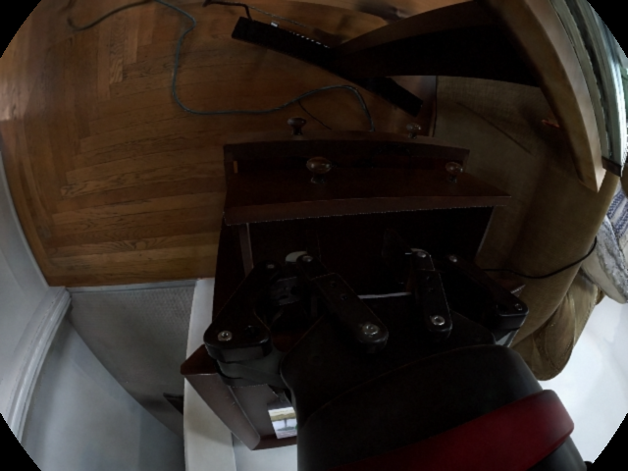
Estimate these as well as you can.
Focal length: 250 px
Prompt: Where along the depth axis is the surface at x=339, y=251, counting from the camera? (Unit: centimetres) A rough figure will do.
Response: 36 centimetres

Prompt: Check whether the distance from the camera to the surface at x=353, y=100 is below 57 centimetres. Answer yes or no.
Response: no

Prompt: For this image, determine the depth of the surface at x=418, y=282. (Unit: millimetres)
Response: 99 millimetres

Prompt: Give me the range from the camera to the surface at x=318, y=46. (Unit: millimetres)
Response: 532 millimetres

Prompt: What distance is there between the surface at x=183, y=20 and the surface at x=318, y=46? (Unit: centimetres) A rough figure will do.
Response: 43 centimetres

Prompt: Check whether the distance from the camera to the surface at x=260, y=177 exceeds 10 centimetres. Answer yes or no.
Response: yes

